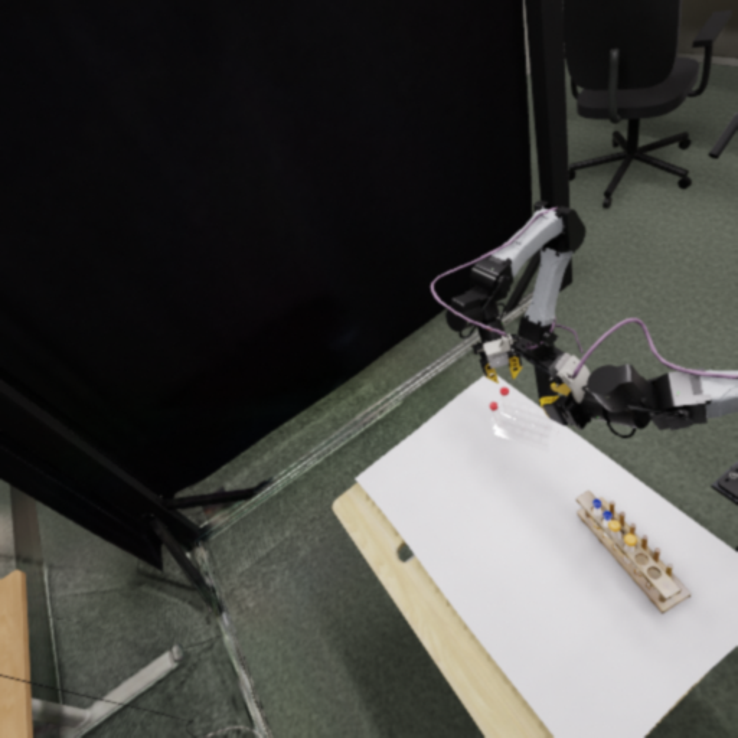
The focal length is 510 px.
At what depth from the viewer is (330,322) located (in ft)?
6.745

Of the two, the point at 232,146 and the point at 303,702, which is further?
the point at 303,702

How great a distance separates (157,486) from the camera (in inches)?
84.06

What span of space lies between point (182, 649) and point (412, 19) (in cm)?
228.0

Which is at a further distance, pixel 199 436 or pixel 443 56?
pixel 199 436

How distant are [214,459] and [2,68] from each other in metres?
1.512

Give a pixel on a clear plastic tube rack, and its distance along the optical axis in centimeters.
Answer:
(523, 428), 123.7 centimeters

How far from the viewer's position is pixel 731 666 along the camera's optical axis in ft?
4.420

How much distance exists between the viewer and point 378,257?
201.2 cm

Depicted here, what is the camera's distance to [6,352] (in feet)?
4.935

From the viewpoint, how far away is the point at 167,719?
5.711ft

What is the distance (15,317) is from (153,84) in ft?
2.528

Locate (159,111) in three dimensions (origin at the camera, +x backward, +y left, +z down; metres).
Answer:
(-1.344, 0.557, -0.683)

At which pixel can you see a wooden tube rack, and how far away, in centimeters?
(669, 590), 91.7 centimeters

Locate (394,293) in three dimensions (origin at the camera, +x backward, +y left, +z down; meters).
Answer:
(-2.173, -0.108, -0.325)

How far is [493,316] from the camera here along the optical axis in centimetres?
113.5

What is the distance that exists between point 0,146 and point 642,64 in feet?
7.788

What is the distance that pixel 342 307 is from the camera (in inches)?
80.77

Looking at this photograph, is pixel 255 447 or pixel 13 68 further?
pixel 255 447
